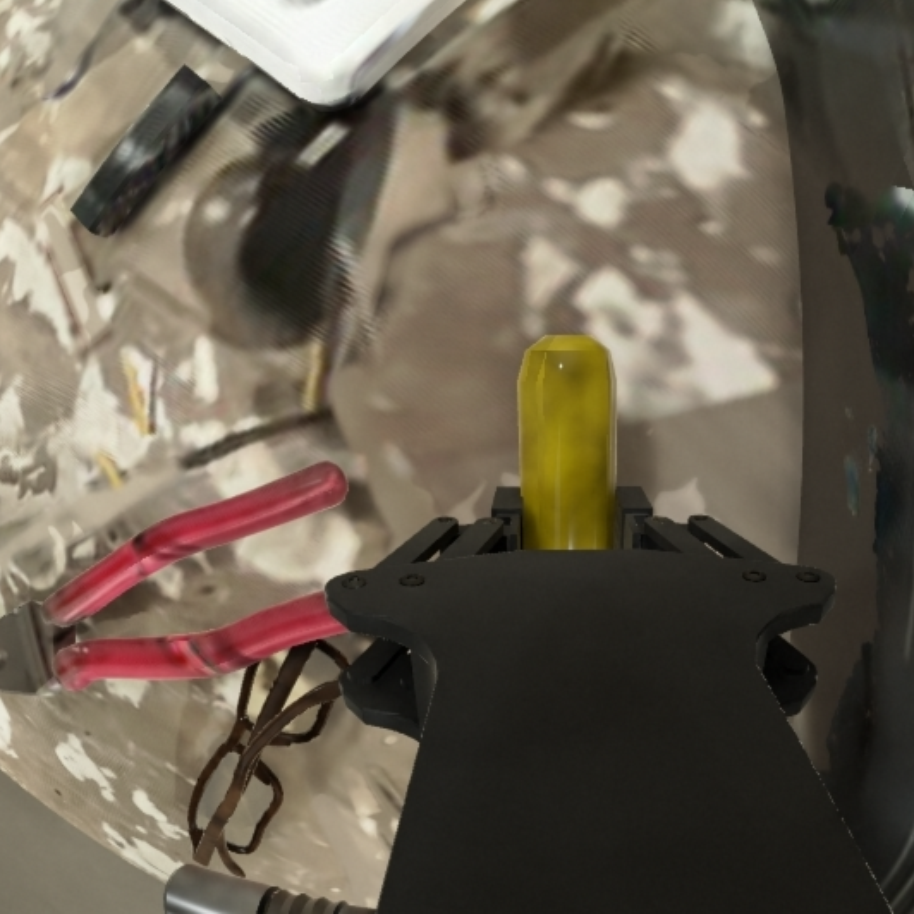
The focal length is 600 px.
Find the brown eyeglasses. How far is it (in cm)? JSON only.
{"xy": [282, 691], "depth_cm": 16.7}
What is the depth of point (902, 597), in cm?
13.7
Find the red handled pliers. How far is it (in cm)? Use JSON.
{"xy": [6, 653], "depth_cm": 15.8}
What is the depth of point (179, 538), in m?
0.168
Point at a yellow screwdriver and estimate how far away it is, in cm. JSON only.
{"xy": [579, 447], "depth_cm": 14.7}
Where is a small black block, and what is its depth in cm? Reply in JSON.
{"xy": [164, 140], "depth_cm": 15.7}
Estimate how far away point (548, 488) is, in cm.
14.8
